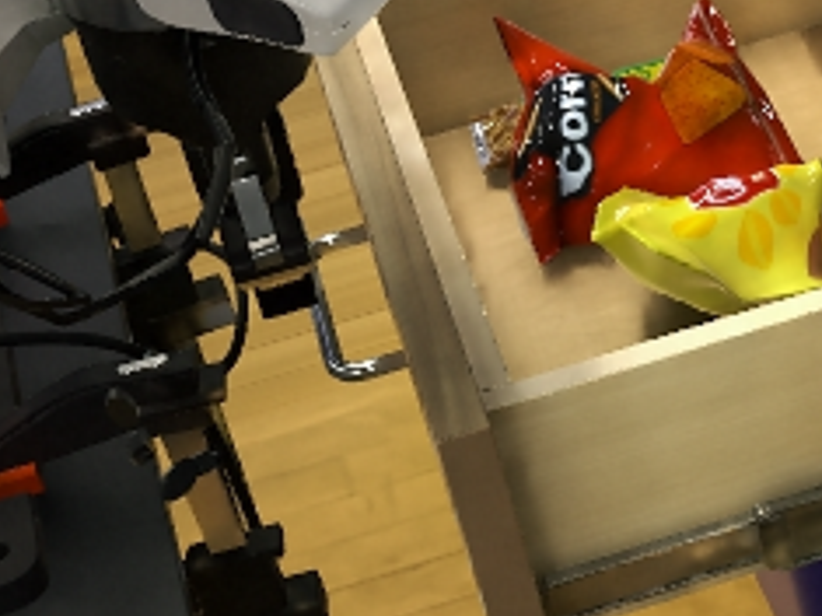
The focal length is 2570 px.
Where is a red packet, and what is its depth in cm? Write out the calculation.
Position in the image: (673, 138)
Edges: (514, 143), (738, 56)
Size in the image = sqrt((738 - 514)^2 + (143 - 56)^2) = 240 px
Real size: about 11.1 cm
Distance = focal length * real size / size in the image = 2570 * 11.1 / 240 = 118.9 cm
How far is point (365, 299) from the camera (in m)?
2.41
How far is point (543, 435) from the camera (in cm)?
89.7
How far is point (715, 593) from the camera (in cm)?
199.5
